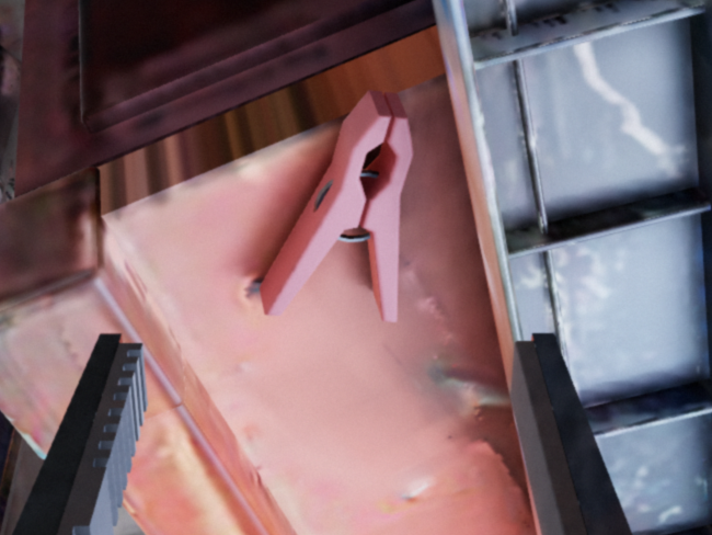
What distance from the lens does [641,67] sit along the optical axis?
0.751 ft

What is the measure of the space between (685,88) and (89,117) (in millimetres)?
130

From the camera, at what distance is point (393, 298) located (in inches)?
9.96

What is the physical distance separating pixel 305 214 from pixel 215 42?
0.169 feet

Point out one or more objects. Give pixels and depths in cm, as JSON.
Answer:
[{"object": "pink clothes peg", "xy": [359, 201], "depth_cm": 23.4}]

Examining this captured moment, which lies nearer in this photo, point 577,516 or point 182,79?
point 577,516

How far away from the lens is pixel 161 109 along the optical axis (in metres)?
0.264

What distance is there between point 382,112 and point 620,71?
0.158 feet

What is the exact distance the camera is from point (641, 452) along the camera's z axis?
0.297m

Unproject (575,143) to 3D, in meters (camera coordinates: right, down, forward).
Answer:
(0.045, -0.025, 0.238)

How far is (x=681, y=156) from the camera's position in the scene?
0.798 ft

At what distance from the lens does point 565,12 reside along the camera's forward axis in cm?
22.0

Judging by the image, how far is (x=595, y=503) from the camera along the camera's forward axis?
15.6 centimetres

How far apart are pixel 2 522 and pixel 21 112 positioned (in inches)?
25.72

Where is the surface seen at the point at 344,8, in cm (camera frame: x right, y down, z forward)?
(-0.3, -5.8, 25.9)

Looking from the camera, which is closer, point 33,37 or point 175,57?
point 175,57

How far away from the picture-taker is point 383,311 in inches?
10.04
